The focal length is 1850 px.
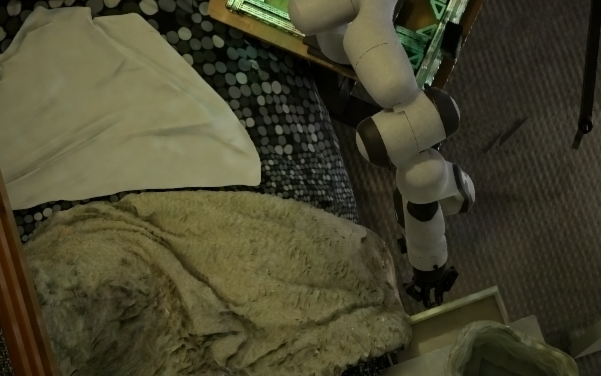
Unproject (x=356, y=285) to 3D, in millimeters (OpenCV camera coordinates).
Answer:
(129, 224, 4255)

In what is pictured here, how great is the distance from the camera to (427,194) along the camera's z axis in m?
3.845

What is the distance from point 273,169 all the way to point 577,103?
1.095m

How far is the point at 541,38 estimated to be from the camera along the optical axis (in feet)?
16.456

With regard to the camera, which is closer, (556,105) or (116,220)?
(116,220)

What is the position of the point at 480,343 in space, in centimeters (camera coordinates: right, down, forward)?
(40.2, 34.7, 412.8)

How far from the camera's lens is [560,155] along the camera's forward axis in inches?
195.35

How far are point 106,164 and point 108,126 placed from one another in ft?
0.290

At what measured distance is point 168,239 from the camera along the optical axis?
4.155 m

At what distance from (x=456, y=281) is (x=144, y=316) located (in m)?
1.155

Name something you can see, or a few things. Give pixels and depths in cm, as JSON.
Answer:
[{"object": "white cloth", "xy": [65, 120], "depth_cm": 425.7}]

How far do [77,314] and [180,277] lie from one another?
24.9 centimetres

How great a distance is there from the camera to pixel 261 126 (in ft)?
14.072

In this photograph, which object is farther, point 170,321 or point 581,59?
point 581,59

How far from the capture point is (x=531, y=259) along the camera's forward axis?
4.918 m

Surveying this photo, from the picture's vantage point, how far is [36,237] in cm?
415.4

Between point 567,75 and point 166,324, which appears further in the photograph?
point 567,75

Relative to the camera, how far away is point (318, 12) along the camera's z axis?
385.4 centimetres
